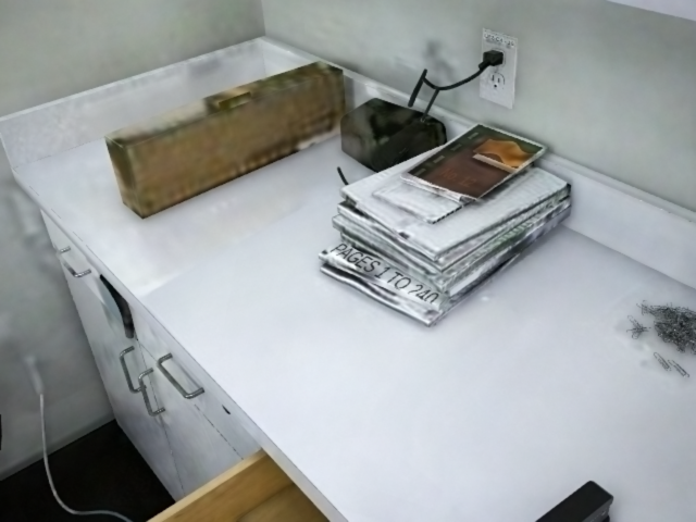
How far is the brown box near [210, 138] from where the picture was taken (inches)? No need to be exact. Number only. -> 50
Which one is less deep in the scene, the point at [635, 24] or the point at [347, 476]? -> point at [347, 476]
the depth at the point at [195, 236] (inches)? No need to be exact. Number only. -> 47
does the camera sit more than 98 in from the point at [655, 218] -> no
Please report the distance between the lens and the point at [459, 153]. I need it in inches. No need to be exact. Number only. -> 45
From where this photo was taken, how far away is the point at [24, 189] (inches)? No need to be exact. Number only. -> 56
Is the point at [21, 481] nearer than 40 in to the camera or not? -> no
